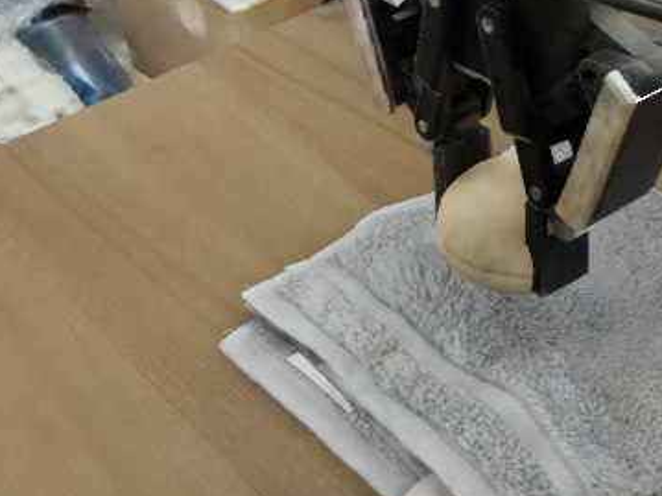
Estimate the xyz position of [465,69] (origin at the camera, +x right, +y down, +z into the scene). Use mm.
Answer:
(43, -57, 441)

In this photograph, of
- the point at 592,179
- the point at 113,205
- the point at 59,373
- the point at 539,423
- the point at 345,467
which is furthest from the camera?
the point at 113,205

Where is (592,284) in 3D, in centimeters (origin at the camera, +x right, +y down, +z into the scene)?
(9.7, 1.4, 51.7)

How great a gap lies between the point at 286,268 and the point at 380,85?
11.7cm

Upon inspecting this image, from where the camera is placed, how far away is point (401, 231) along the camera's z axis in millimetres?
543

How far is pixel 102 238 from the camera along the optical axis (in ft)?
2.000

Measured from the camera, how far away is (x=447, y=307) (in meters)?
0.508

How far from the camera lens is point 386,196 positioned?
610mm

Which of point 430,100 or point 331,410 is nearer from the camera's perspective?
point 430,100

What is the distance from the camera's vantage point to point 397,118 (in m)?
0.664

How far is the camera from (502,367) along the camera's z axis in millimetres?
467

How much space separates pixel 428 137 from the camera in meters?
0.469

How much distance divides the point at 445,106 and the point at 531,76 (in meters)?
0.050

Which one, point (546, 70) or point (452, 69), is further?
point (452, 69)

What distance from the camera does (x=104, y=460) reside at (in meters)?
0.494

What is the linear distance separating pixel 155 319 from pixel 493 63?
0.205 m

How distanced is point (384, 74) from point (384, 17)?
2.0 centimetres
